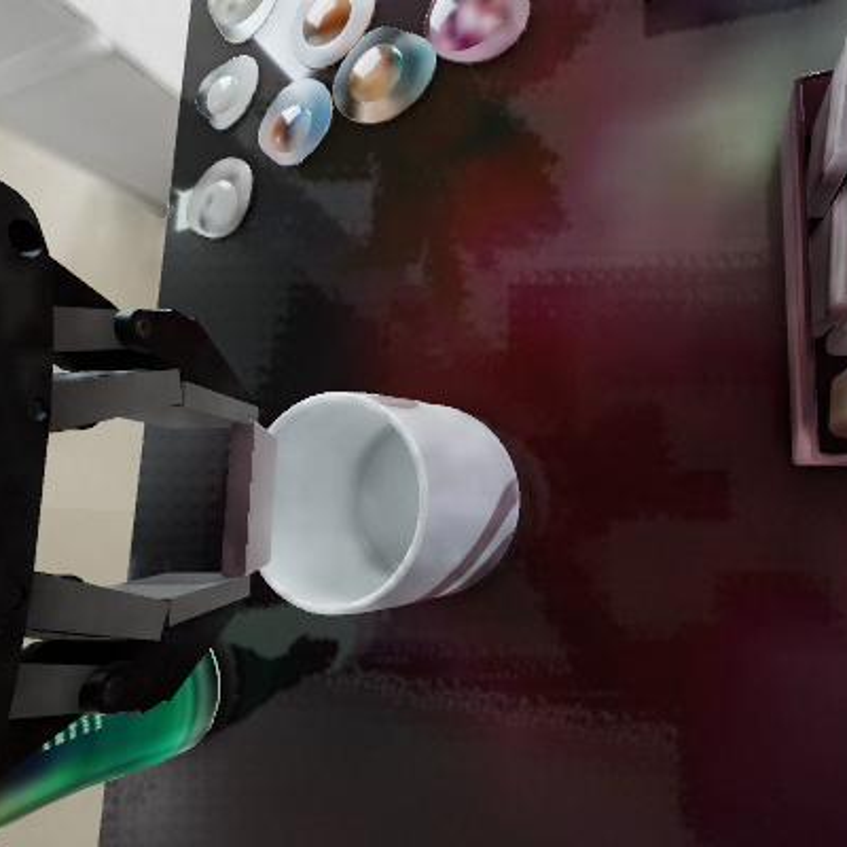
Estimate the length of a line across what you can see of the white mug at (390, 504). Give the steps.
Physical span ≈ 7.7 cm
Endpoints: (383, 607), (399, 398)
Span in the image = √((399 - 383)² + (607 - 398)²) = 210 px
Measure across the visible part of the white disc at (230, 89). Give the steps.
Physical span ≈ 5.4 cm
Endpoints: (204, 116), (256, 64)
Span in the image = √((256 - 204)² + (116 - 64)²) = 74 px
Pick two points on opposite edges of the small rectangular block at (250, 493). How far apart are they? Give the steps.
Physical span ≈ 4.3 cm
Endpoints: (244, 575), (256, 422)
Span in the image = √((256 - 244)² + (575 - 422)²) = 153 px
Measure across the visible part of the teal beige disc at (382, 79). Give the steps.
Physical span ≈ 6.1 cm
Endpoints: (361, 122), (406, 32)
Span in the image = √((406 - 361)² + (122 - 32)²) = 101 px
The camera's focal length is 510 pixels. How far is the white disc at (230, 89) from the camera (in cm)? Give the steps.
Depth = focal length · physical span / span in the image = 510 · 5.4 / 74 = 37.2 cm
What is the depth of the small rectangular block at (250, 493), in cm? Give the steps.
Depth = focal length · physical span / span in the image = 510 · 4.3 / 153 = 14.3 cm
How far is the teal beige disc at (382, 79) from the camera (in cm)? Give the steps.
Depth = focal length · physical span / span in the image = 510 · 6.1 / 101 = 30.8 cm
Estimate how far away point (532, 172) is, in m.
0.276
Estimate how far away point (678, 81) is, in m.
0.252
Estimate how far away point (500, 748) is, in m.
0.244
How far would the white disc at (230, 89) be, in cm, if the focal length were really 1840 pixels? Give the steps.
Depth = focal length · physical span / span in the image = 1840 · 5.4 / 74 = 134.3 cm
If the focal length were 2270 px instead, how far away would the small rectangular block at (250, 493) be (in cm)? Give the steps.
Depth = focal length · physical span / span in the image = 2270 · 4.3 / 153 = 63.8 cm
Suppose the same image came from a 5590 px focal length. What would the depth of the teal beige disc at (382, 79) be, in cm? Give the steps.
Depth = focal length · physical span / span in the image = 5590 · 6.1 / 101 = 337.6 cm
